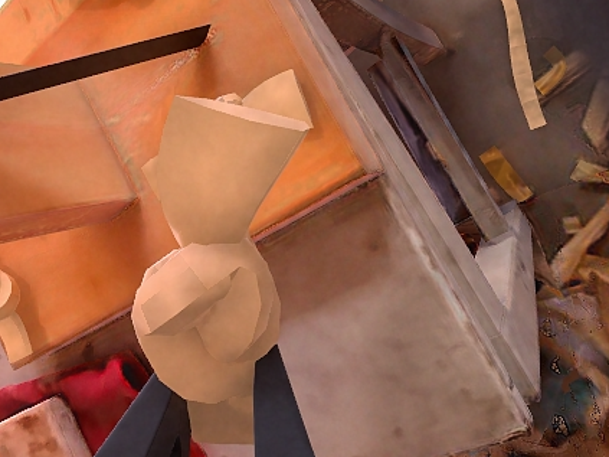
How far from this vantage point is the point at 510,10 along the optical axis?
57.5cm

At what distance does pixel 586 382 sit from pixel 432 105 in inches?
10.30

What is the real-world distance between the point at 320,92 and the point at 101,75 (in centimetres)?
9.4

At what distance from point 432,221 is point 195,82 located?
10.9 centimetres

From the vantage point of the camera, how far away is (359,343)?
20.5 centimetres

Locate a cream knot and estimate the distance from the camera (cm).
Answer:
[210,302], 7.4 cm

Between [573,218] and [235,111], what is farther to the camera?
[573,218]

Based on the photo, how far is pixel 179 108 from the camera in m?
0.066

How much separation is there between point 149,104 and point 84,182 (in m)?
0.039

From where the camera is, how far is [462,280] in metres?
0.213

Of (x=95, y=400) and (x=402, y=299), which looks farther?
(x=95, y=400)

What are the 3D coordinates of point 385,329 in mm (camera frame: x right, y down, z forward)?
(31, 39, 200)

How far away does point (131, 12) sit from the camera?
0.192 meters

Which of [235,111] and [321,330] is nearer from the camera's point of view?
[235,111]

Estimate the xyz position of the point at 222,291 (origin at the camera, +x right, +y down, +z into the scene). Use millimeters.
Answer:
(-12, 9, 73)

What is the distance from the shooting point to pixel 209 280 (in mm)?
71

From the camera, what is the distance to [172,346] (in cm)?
7.7

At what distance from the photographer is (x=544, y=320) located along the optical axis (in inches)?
19.09
